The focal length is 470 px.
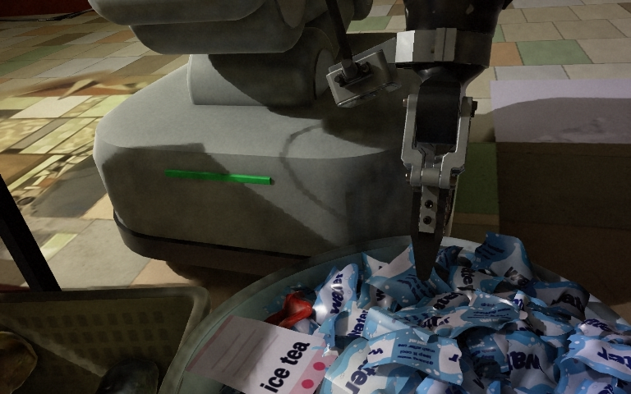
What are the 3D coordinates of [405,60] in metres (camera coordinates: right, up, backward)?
(0.057, 0.086, -0.293)

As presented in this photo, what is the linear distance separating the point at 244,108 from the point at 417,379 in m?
0.441

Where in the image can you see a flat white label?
(271, 368)

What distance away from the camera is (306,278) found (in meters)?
0.565

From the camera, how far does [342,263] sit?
0.575m

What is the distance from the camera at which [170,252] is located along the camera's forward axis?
0.721 metres

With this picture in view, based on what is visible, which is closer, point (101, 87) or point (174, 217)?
point (174, 217)

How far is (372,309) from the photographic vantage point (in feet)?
1.365

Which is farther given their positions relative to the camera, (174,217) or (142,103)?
(142,103)

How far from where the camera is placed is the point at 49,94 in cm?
178.7

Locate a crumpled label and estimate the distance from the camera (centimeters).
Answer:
(490,313), 41.6 centimeters

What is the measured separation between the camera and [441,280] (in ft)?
1.548

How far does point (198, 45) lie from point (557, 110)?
981 millimetres

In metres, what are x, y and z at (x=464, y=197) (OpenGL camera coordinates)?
(0.287, -0.001, -0.897)

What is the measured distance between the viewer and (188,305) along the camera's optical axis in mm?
542

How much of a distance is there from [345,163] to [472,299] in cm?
21.4

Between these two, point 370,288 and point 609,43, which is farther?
point 609,43

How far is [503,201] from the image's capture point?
872mm

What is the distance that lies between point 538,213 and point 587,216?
0.077 meters
